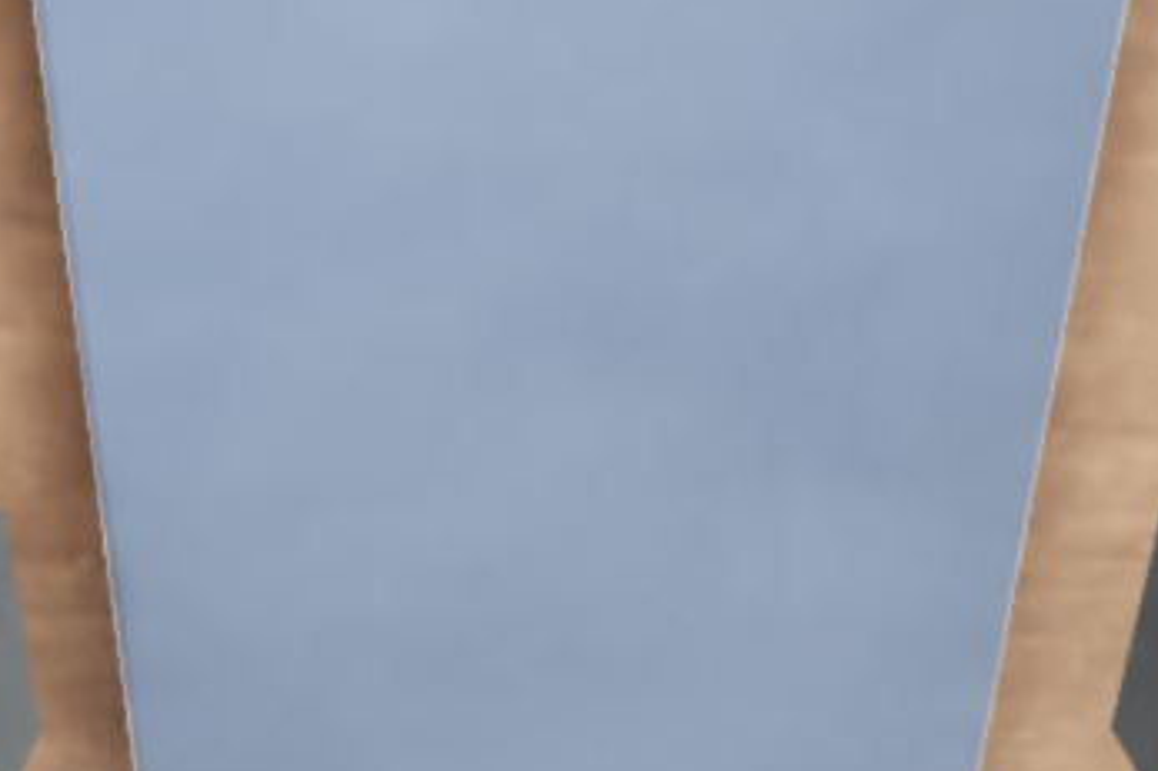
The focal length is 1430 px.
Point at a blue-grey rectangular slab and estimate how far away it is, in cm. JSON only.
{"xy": [595, 108], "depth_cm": 13.6}
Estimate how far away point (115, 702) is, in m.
0.172
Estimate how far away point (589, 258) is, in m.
0.142
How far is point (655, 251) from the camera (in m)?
0.143
